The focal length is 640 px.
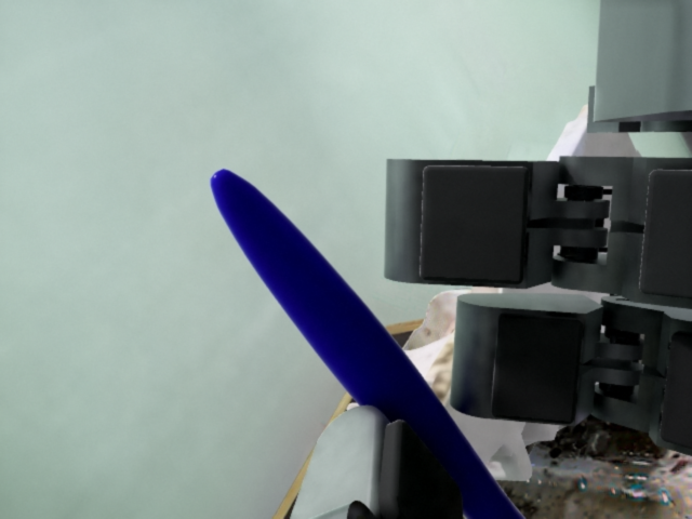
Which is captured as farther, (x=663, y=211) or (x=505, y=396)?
(x=505, y=396)

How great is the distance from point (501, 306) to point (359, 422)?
0.116 ft

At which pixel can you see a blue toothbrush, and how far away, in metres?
[260, 237], 0.112 metres

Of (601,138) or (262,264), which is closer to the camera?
(262,264)

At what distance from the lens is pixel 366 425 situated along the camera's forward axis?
115 mm

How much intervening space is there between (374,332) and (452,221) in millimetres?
26

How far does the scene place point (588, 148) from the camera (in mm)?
466

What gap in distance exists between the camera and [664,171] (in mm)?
102

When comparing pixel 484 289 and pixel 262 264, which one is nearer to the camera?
pixel 262 264

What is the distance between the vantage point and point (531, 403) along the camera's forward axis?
4.83 inches

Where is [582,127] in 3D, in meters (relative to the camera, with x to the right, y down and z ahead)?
(0.176, -0.098, 0.475)

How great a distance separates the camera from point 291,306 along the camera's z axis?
116 mm

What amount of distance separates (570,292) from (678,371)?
299 millimetres

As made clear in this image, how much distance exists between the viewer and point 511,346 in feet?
0.399

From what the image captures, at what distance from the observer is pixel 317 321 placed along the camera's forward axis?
0.116m

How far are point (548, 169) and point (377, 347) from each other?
0.148 ft

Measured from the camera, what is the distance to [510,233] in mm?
111

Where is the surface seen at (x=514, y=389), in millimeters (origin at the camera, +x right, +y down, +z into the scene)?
(32, 25, 123)
